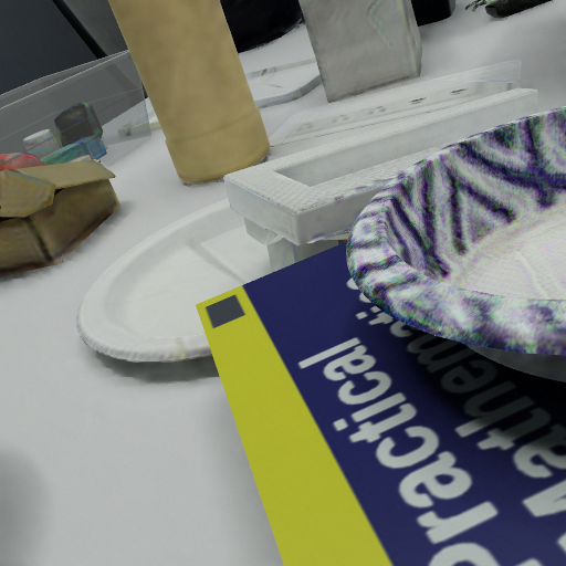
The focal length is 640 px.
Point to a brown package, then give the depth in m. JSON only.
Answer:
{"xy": [46, 227], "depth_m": 0.524}

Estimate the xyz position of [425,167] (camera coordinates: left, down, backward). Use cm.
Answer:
(-4.9, -4.0, -22.4)

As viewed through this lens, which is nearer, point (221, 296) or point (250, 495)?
point (250, 495)

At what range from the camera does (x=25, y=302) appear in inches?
18.77

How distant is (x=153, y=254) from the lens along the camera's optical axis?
0.45 metres

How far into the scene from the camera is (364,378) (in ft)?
0.63

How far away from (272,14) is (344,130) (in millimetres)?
983

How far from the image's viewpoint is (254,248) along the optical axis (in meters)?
0.42

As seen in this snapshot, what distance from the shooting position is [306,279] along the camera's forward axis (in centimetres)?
26.1

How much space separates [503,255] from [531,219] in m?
0.02

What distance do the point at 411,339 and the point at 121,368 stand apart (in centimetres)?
19.1

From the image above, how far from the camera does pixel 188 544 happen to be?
21.9cm

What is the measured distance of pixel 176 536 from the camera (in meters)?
0.22

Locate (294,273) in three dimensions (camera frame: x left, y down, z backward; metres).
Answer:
(-0.005, -0.004, -0.269)

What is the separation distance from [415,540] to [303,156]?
25.9 cm

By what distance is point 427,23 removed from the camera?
0.99m

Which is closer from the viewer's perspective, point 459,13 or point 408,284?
point 408,284
